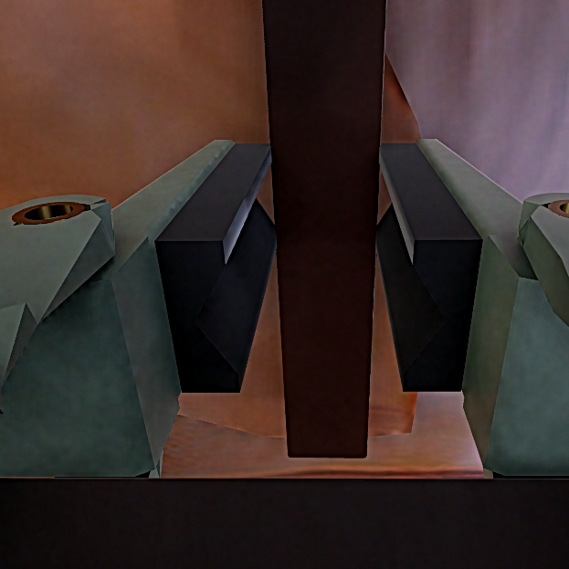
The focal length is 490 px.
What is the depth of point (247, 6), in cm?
10.3
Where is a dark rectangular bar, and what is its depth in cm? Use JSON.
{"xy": [305, 38], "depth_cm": 8.7}
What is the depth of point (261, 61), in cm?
10.7
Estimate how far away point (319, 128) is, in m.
0.09
